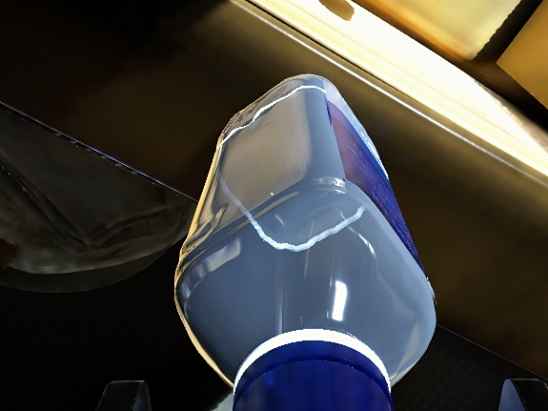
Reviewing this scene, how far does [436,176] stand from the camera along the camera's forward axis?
27.0cm

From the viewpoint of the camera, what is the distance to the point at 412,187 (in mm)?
273

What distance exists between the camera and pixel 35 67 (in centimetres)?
26.1

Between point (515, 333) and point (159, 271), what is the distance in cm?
88.1

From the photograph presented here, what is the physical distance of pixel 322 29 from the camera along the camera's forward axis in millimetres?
269

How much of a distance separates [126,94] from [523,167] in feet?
0.614

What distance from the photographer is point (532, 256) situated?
0.937ft

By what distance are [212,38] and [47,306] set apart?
1.039 metres

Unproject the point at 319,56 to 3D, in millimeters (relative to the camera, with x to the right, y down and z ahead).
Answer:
(20, -65, 250)

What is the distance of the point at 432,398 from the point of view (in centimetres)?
122.2

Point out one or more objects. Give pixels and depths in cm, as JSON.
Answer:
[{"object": "water bottle", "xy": [309, 239], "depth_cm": 12.6}]

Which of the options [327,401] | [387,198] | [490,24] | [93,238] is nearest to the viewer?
[327,401]

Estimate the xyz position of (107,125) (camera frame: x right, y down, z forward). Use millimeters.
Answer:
(-77, -37, 273)

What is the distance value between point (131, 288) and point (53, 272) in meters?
0.406

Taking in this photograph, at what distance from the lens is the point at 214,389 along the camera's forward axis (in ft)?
4.051

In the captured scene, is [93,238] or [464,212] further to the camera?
[93,238]

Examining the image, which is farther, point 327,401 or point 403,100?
point 403,100

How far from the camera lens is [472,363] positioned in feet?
3.870
